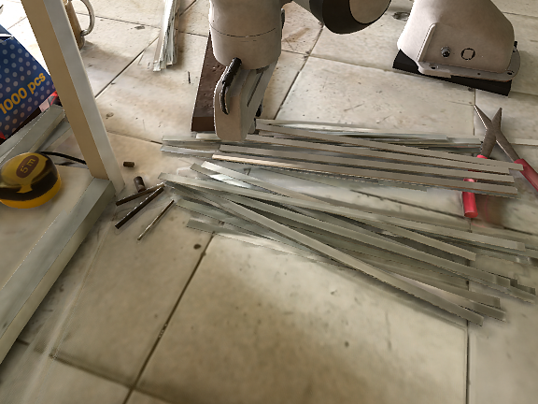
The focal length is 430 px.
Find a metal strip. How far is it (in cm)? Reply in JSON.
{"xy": [300, 217], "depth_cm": 54.9}
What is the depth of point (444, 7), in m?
0.724
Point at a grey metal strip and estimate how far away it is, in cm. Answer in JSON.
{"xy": [229, 219], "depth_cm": 55.4}
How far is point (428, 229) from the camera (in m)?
0.537
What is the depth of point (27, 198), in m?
0.506
